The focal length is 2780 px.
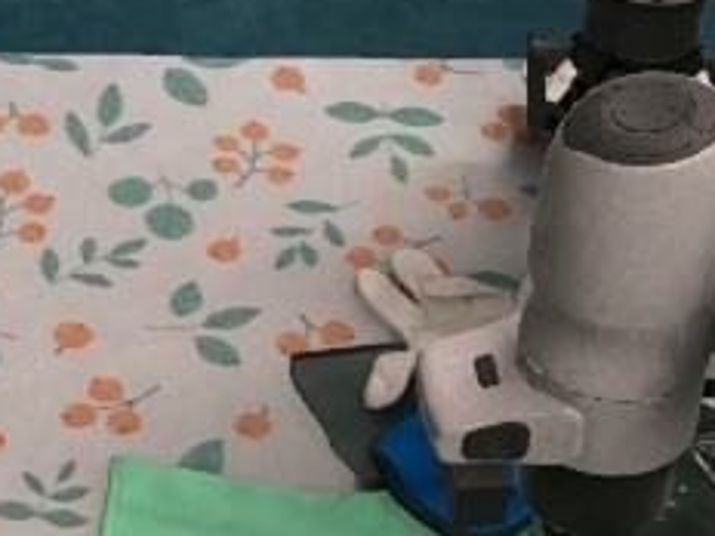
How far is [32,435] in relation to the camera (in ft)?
5.321

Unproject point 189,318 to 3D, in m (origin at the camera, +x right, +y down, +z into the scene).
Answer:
(-0.104, 0.031, 1.710)

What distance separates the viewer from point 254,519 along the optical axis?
1573 mm

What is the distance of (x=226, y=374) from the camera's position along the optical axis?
1.674m

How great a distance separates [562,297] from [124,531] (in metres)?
0.424

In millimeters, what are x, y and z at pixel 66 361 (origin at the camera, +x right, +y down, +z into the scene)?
(-176, 57, 1673)

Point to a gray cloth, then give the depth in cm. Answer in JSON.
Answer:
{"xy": [346, 374], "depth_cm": 167.8}

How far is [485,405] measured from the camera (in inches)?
49.78

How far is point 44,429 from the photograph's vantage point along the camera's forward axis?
162.6 centimetres

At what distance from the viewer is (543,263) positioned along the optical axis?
4.020 ft

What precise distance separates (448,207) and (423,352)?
517 millimetres

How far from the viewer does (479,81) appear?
192.0 cm

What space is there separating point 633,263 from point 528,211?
62.0 cm

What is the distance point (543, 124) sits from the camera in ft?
5.814
